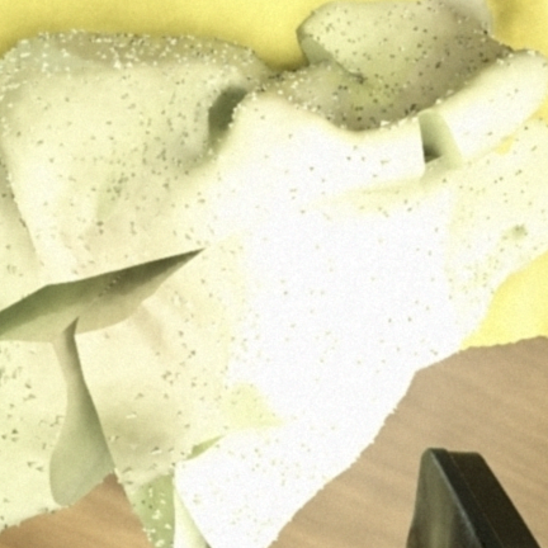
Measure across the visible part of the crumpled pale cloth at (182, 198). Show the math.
True size ≈ 13.2 cm
Edges: (30, 38), (388, 415)
Size in pixels = √((388 - 30)² + (415 - 38)²) = 520 px
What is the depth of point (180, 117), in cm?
20.7
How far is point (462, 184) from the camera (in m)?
0.209
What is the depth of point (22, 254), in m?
0.188
